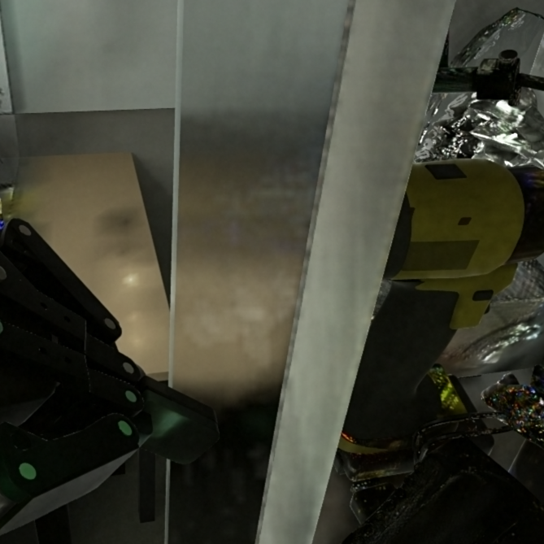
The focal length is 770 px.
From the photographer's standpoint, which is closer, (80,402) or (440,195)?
(80,402)

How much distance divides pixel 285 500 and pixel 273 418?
0.029 m

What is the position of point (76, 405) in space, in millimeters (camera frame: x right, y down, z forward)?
(-65, 45, 252)

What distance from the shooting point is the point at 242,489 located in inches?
8.85

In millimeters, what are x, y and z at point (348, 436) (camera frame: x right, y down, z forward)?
(50, 108, 501)

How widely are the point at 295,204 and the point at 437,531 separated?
35.7cm

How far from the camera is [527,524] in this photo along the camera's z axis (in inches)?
16.25

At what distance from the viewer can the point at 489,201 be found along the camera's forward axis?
0.401 metres

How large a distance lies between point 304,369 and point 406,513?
1.051 ft

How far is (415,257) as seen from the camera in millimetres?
402

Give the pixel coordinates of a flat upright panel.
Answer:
[263,88]

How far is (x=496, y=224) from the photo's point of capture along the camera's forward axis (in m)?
0.404

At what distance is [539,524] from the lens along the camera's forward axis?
41.3 centimetres

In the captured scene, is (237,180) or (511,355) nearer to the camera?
(237,180)

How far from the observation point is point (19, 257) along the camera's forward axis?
265 mm

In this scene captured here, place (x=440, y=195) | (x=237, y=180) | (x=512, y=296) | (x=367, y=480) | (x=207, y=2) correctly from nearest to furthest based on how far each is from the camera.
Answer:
(x=237, y=180)
(x=207, y=2)
(x=440, y=195)
(x=367, y=480)
(x=512, y=296)

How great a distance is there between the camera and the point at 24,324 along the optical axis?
236 mm

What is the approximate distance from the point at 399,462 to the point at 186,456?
26.6cm
